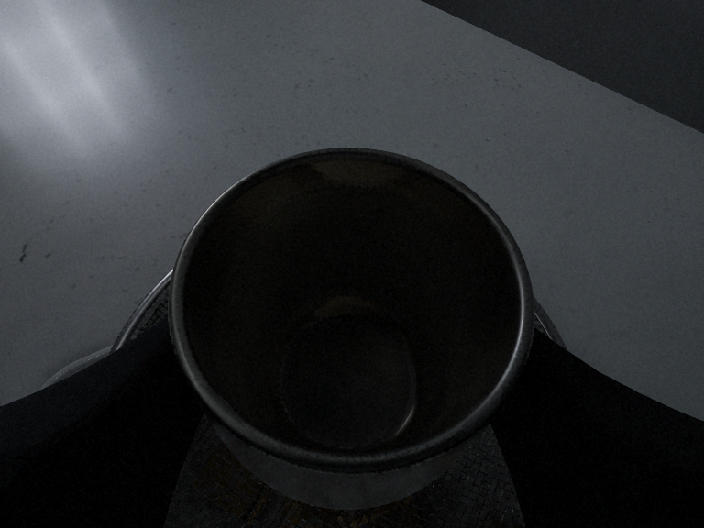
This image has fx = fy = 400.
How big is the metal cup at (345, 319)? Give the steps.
True size ~ 6.8 cm
Opposite edges: (223, 442), (474, 191)
Apparent size = sqrt((474 - 223)**2 + (442 - 191)**2) = 355 px
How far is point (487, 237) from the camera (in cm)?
8.6
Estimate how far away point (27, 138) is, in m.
0.319
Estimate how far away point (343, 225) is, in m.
0.115
